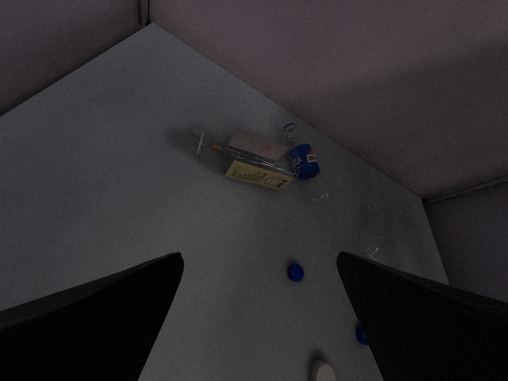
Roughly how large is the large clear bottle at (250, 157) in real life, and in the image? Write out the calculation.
Actual size ~ 20.7 cm
Edges: (190, 138), (299, 173)
Apparent size = sqrt((299 - 190)**2 + (173 - 138)**2) = 114 px
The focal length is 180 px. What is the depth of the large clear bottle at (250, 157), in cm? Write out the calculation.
Depth = focal length * actual size / apparent size = 180 * 20.7 / 114 = 32.7 cm
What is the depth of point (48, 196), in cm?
23.7
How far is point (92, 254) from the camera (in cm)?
23.2
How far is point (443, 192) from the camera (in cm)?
75.1
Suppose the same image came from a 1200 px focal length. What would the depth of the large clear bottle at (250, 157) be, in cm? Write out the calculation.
Depth = focal length * actual size / apparent size = 1200 * 20.7 / 114 = 217.9 cm
